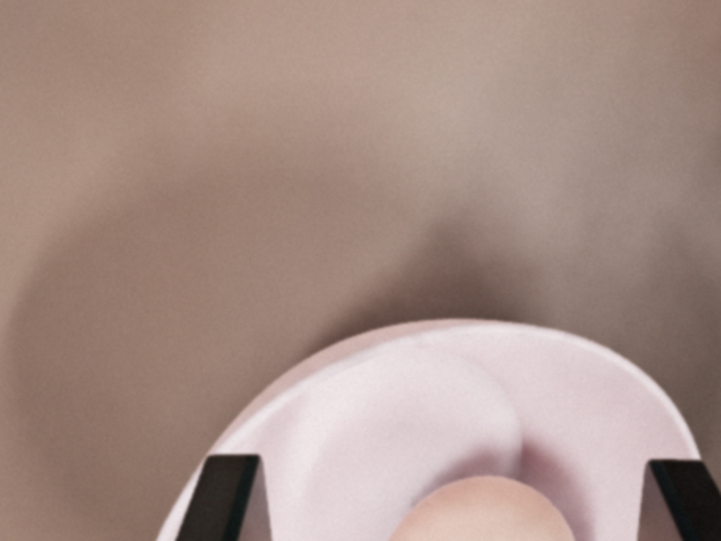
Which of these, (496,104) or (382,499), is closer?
(496,104)

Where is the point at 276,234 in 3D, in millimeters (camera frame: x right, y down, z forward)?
(-18, -8, 185)

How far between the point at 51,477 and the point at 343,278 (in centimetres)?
7.7

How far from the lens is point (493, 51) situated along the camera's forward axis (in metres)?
0.182

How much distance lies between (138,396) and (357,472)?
54mm

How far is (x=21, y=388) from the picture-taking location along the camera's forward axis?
183 millimetres

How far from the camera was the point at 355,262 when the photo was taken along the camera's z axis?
191 millimetres

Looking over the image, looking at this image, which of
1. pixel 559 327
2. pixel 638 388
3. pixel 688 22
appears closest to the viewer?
pixel 638 388

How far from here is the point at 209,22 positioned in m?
0.167

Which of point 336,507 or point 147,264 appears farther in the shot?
point 336,507

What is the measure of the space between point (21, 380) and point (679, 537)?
13.9 cm

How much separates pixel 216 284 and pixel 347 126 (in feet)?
0.144

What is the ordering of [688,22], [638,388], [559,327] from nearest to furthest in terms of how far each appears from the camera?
1. [638,388]
2. [688,22]
3. [559,327]

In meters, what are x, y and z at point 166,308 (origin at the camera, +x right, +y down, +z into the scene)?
(-0.041, 0.008, 0.185)

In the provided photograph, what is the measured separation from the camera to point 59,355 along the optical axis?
0.183 m

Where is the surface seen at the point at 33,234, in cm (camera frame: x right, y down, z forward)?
(-6.4, -0.7, 17.3)

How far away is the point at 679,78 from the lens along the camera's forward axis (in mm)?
195

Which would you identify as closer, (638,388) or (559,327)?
(638,388)

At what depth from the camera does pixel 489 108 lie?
0.186 m

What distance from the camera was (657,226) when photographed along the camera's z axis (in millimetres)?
207

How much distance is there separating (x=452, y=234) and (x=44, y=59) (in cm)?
9.1

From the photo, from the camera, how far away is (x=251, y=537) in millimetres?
99

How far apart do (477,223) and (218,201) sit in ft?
0.192
